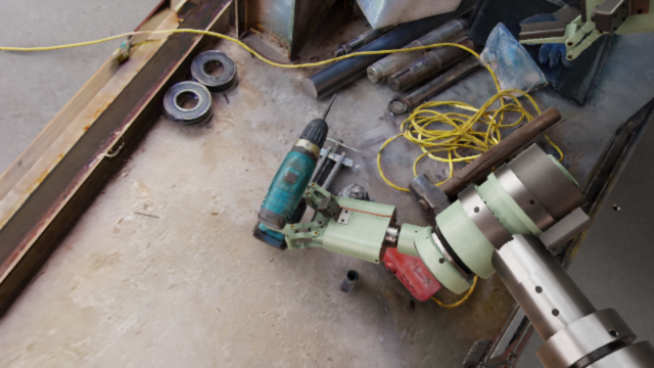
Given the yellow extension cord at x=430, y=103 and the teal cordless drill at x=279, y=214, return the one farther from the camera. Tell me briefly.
The yellow extension cord is farther.

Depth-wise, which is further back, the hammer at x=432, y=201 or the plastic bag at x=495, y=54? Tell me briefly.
I'd go with the plastic bag.

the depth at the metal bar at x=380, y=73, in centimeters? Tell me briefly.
The metal bar at x=380, y=73 sits about 112.2cm away.

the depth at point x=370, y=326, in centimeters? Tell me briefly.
It's roughly 91.0cm from the lens.

